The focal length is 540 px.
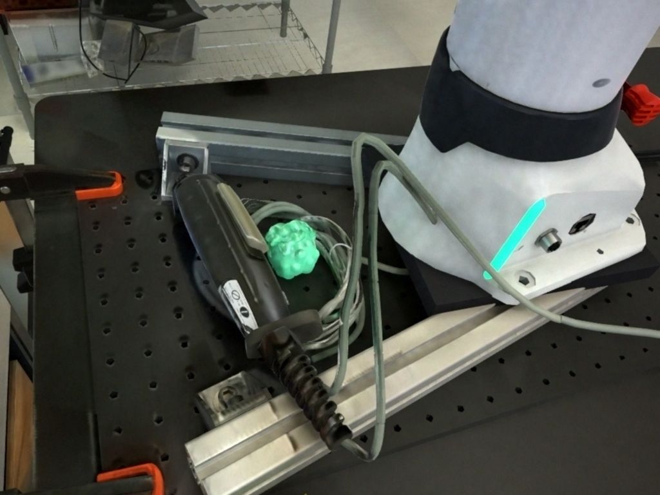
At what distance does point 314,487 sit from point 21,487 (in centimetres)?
56.9

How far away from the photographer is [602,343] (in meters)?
0.440

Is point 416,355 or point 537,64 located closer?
point 537,64

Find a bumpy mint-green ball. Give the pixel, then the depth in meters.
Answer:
(300, 254), 0.404 meters

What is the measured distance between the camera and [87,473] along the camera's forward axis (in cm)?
33.8

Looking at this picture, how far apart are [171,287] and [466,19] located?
0.283 m

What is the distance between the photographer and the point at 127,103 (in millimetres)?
573

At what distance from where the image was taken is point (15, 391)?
2.502ft

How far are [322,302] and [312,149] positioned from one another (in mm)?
145

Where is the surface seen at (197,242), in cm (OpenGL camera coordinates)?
(-9.9, 0.4, -40.1)

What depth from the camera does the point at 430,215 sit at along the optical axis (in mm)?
372

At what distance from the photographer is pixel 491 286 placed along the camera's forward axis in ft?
1.272

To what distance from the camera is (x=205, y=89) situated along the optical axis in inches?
23.89

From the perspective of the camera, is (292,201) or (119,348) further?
(292,201)

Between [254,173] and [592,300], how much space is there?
0.323m

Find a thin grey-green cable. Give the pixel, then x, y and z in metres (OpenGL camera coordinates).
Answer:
[378, 373], at (0.027, -0.070, -0.298)

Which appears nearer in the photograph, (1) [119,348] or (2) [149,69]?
(1) [119,348]

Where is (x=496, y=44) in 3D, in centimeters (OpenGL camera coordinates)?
(9.1, 11.1, -29.1)

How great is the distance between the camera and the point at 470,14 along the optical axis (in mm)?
301
